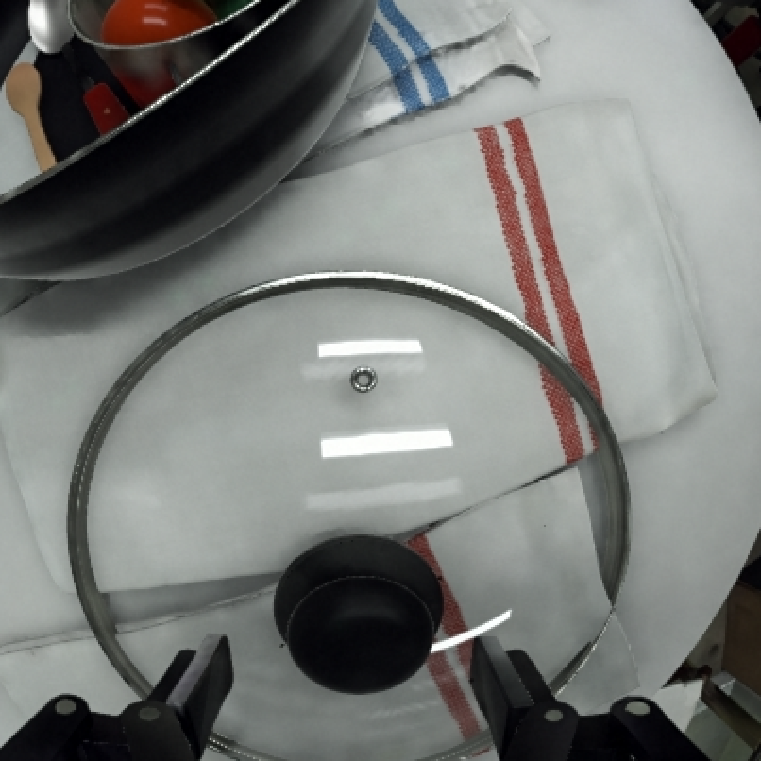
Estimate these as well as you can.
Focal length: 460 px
- Would moving the gripper 2 cm in its pointing direction leave it still before the red handled utensil at (53,31)?
- yes
- What is the separation between the fingertips and the spot at pixel (14,567), in centimeters? Use a full sentence.
- The distance separating the spot at pixel (14,567) from the fingertips is 18.3 cm.
- Looking at the image, is the spot at pixel (478,257) situated on the gripper's left or right? Use a full sentence.
- To reach the spot at pixel (478,257), the hand has to go right.
- does the spot at pixel (36,344) fall within 8 cm of gripper tips
- no
- Which way is the red handled utensil at (53,31) from the fingertips, left or right, and how far, in centimeters? Use a full sentence.
- To be in line with the red handled utensil at (53,31), the fingertips should slide 17.1 cm to the left.
- How far does the hand need to go straight ahead to be even with the spot at pixel (478,257), in centimeters? Use a full sentence.
- Along the gripper's pointing direction, the spot at pixel (478,257) lies ahead of the fingertips by 5.0 cm.
